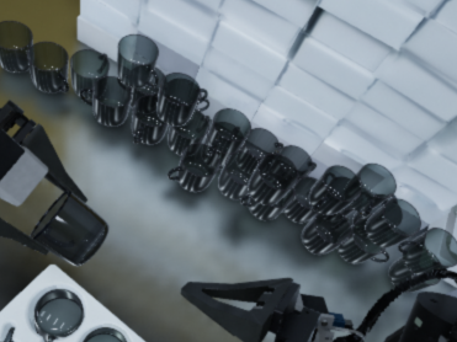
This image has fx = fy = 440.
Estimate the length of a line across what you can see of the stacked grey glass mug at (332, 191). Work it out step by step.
Physical size ~ 4.9 cm
Edge pixels: (319, 178), (347, 205)
Size in pixels = sqrt((347 - 319)**2 + (205 - 178)**2) = 39 px
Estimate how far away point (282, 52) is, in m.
0.547
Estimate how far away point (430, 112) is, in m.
0.508
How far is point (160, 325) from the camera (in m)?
0.537
